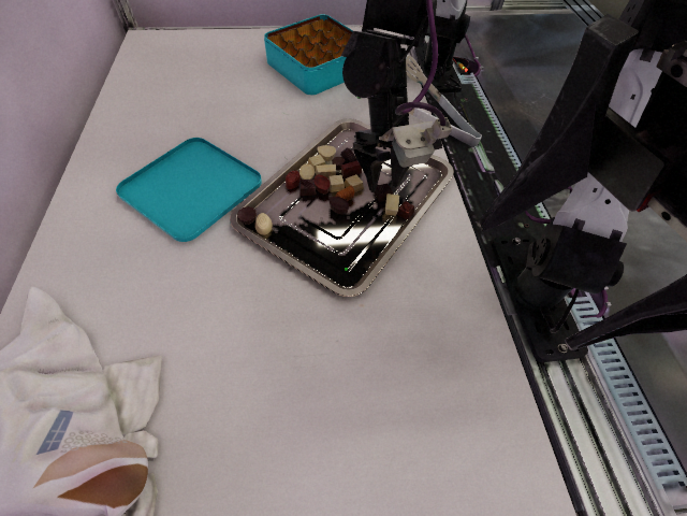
Between the surface at 585,455 and the surface at 6,110, the nearer to the camera turns out to be the surface at 585,455.
The Euclidean distance from the blue box lid near 194,165 to the surface at 245,91 measures 9.6 in.
Of the surface at 287,343 and the blue box lid near 194,165, the camera is closer to the surface at 287,343.
Of the surface at 160,110 and the surface at 487,378, the one with the larger depth is the surface at 160,110.
